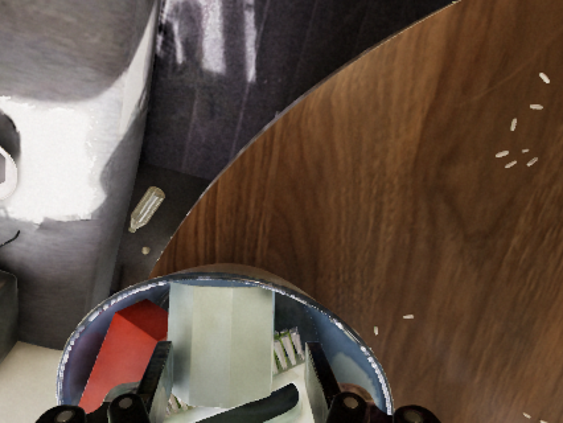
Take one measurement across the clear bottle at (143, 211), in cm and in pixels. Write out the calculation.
True span ≈ 20.5 cm
Endpoints: (130, 231), (159, 189)
Span in pixels = √((159 − 130)² + (231 − 189)²) = 51 px
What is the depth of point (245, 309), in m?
0.158
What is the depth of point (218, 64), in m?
1.187
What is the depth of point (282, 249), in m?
0.221
